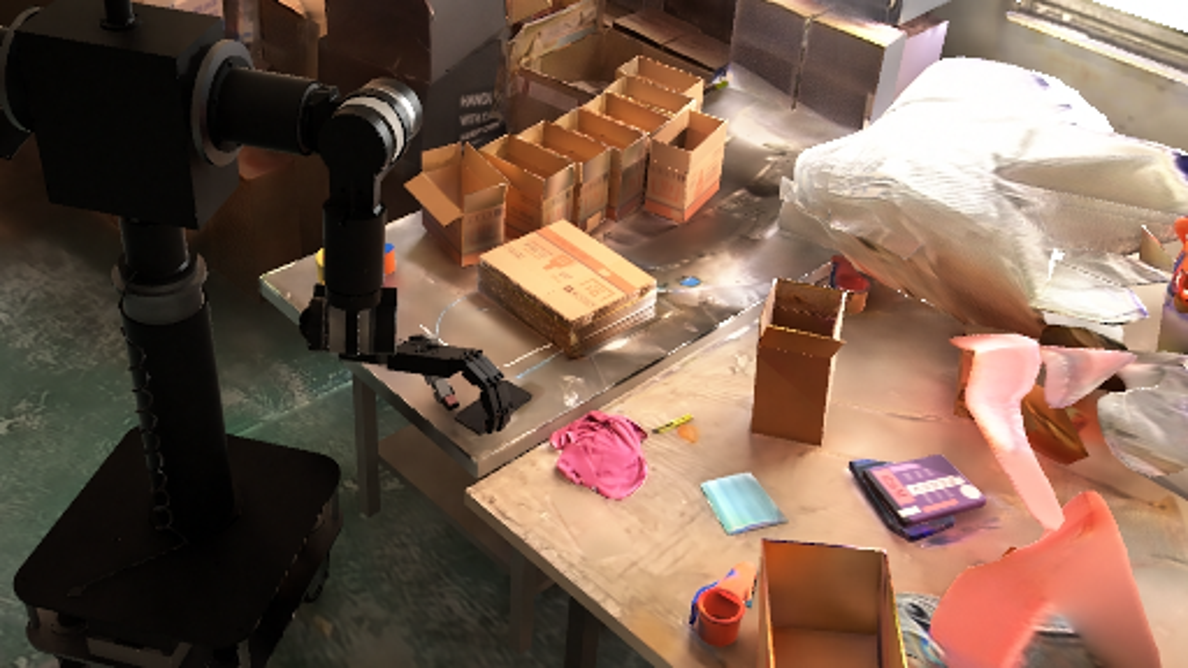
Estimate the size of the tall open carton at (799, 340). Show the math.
Physical span ~ 32.6 cm
Opposite edges: (780, 437), (811, 283)
Span in the image = sqrt((811 - 780)**2 + (437 - 283)**2) = 157 px
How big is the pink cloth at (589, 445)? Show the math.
Physical span ~ 20.4 cm
Opposite edges: (556, 431), (647, 470)
Span in the image = sqrt((647 - 556)**2 + (470 - 431)**2) = 99 px
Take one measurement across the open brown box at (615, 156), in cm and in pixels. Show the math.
Physical span ~ 25.6 cm
Opposite edges: (590, 111), (640, 201)
Span in the image = sqrt((640 - 590)**2 + (201 - 111)**2) = 103 px
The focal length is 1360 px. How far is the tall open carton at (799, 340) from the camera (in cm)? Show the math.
Depth = focal length * physical span / span in the image = 1360 * 32.6 / 157 = 282.4 cm
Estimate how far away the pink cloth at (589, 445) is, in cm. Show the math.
Depth = focal length * physical span / span in the image = 1360 * 20.4 / 99 = 280.2 cm
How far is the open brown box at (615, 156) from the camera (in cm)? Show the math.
Depth = focal length * physical span / span in the image = 1360 * 25.6 / 103 = 338.0 cm
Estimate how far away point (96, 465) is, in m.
3.656
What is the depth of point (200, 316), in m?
2.658
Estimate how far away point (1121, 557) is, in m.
2.395
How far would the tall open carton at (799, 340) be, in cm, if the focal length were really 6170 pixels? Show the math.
Depth = focal length * physical span / span in the image = 6170 * 32.6 / 157 = 1281.2 cm
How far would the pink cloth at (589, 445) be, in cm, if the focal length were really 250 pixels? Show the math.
Depth = focal length * physical span / span in the image = 250 * 20.4 / 99 = 51.5 cm
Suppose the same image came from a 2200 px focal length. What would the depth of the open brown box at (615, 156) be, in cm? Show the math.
Depth = focal length * physical span / span in the image = 2200 * 25.6 / 103 = 546.8 cm
